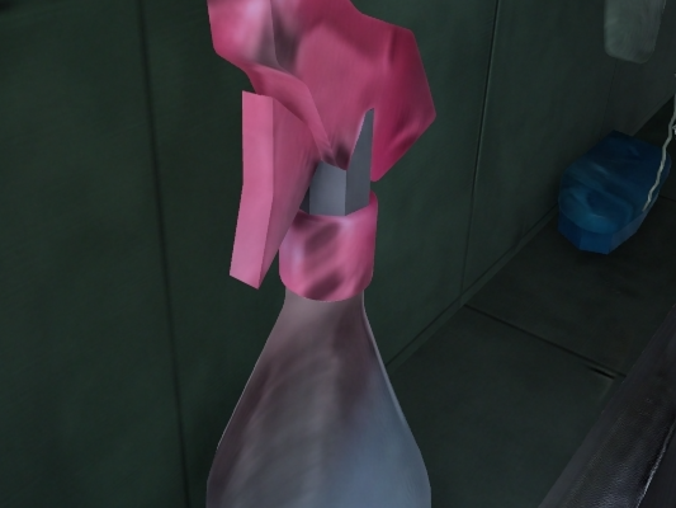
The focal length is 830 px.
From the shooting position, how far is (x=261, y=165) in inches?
7.96

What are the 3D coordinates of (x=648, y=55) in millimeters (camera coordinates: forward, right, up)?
(372, 141, 90)

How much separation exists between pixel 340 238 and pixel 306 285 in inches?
0.74

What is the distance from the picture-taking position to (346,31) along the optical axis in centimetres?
19.5

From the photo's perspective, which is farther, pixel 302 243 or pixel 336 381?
pixel 336 381

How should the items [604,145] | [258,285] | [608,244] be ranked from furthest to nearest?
[604,145], [608,244], [258,285]

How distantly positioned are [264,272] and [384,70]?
0.199ft

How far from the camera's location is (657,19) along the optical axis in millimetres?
365

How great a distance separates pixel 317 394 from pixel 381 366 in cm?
2.6

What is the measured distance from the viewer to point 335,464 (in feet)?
0.844

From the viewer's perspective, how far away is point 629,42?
365 mm

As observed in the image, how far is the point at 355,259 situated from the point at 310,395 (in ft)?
0.153

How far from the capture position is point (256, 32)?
0.178 meters

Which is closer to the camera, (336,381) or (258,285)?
(258,285)

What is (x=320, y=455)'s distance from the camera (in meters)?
0.256

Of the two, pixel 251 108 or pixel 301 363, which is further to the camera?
pixel 301 363

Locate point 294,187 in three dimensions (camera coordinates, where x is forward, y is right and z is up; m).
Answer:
(0.211, -0.011, 0.017)

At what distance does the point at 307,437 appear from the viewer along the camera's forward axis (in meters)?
0.255

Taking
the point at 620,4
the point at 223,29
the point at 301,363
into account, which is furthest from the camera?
the point at 620,4

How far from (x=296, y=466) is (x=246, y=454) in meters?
0.019

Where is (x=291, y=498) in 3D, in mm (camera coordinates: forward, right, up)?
(260, -15, -77)

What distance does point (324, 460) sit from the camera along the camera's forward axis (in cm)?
25.6
